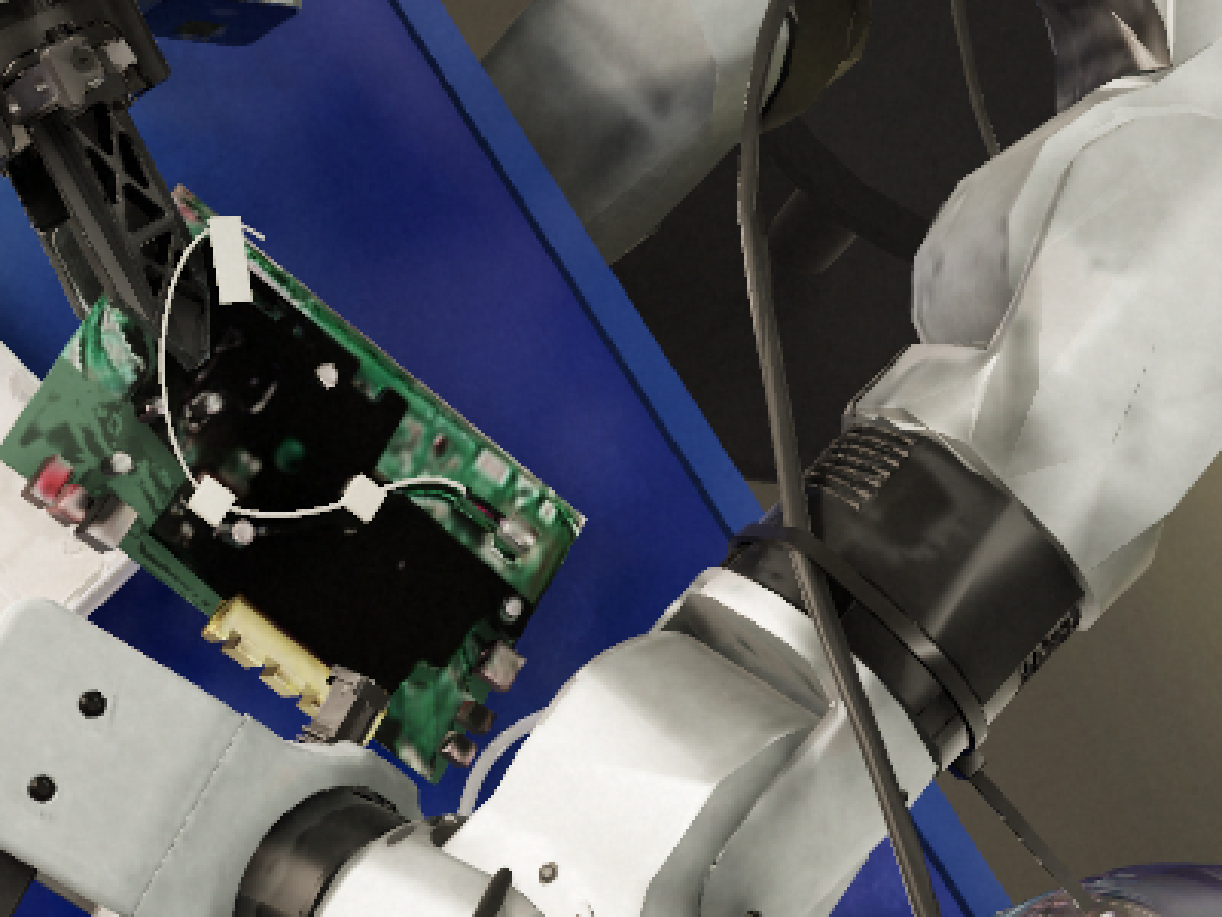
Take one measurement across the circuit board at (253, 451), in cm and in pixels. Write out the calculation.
Actual span ≈ 16.4 cm
Opposite edges: (83, 320), (524, 660)
Apparent span = sqrt((524 - 83)^2 + (660 - 320)^2) = 557 px
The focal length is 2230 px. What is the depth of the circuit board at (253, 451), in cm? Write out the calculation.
Distance = focal length * actual span / apparent span = 2230 * 16.4 / 557 = 65.7 cm
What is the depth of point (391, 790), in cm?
48.6
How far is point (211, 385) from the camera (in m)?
0.623
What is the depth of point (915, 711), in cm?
41.5
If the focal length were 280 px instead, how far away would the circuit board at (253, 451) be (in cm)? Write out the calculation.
Distance = focal length * actual span / apparent span = 280 * 16.4 / 557 = 8.2 cm
